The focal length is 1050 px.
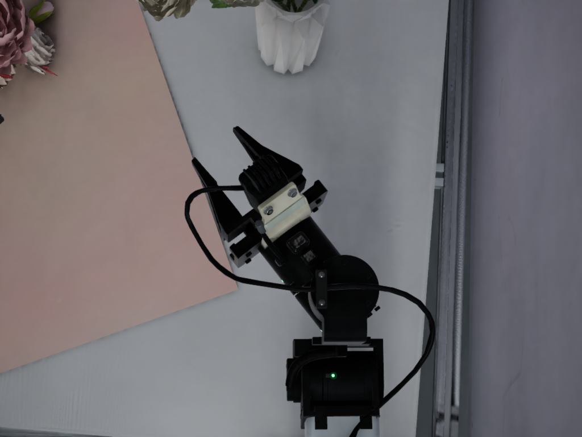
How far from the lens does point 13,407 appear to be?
4.217 ft

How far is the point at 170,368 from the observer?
129.6 centimetres

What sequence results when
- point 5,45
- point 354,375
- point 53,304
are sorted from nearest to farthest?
point 5,45
point 354,375
point 53,304

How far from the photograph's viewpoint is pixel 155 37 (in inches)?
52.76

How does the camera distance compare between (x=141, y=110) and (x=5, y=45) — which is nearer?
(x=5, y=45)

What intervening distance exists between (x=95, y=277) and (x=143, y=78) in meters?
0.259

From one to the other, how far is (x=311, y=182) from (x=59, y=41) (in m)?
0.367

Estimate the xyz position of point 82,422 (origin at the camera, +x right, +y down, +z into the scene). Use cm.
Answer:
(-25.6, 25.0, 128.6)

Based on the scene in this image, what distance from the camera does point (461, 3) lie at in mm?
1387

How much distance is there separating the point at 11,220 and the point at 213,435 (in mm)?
366

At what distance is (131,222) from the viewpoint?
1.311m

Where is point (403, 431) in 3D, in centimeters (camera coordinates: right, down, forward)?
(14.0, 26.3, 129.8)

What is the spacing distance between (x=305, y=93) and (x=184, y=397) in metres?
0.411

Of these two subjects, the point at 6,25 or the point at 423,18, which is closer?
the point at 6,25

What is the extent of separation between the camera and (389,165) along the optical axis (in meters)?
1.332

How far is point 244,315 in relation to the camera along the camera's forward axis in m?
1.306

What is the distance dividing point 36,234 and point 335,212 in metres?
0.374

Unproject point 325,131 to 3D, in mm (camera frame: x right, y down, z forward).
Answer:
(44, -110, 1334)

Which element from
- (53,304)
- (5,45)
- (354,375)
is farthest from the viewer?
(53,304)

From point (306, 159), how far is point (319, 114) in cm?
6.0

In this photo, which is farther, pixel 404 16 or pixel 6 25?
pixel 404 16

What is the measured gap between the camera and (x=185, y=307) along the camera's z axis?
130.3 centimetres

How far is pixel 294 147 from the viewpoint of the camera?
1.331m
